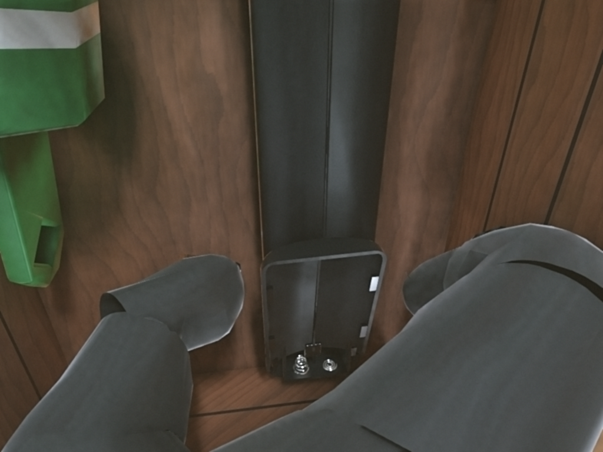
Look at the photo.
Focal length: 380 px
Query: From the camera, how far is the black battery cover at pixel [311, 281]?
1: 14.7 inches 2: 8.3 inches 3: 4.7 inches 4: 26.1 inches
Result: 3: 4.7 inches
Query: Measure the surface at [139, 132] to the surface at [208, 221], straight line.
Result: 1.3 inches
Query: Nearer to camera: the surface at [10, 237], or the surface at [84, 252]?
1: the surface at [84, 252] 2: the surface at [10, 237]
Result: 2: the surface at [10, 237]
